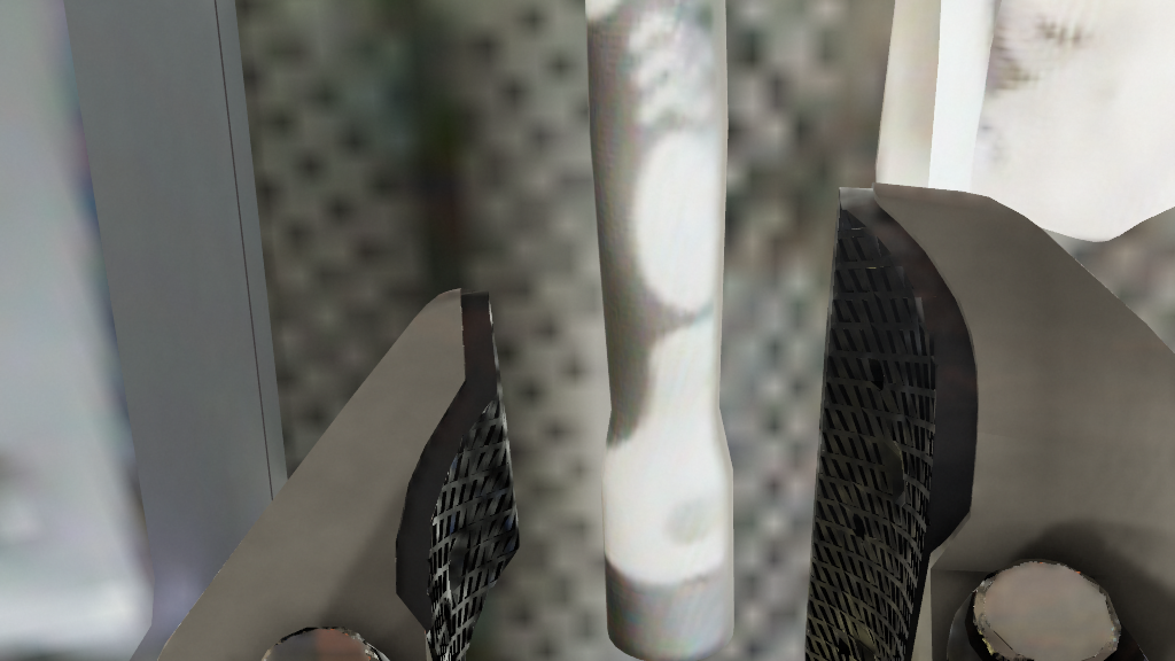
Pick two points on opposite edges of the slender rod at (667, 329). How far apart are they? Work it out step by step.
Actual size: about 1.2 cm
Edge pixels: (604, 331), (721, 328)
Size in the image = sqrt((721 - 604)^2 + (331 - 328)^2) = 117 px
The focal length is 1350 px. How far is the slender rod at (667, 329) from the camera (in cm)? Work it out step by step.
Depth = focal length * actual size / size in the image = 1350 * 1.2 / 117 = 13.8 cm
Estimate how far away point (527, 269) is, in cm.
15.4
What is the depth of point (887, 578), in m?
0.107
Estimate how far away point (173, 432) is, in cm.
13.3
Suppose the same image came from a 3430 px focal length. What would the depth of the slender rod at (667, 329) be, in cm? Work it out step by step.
Depth = focal length * actual size / size in the image = 3430 * 1.2 / 117 = 35.2 cm
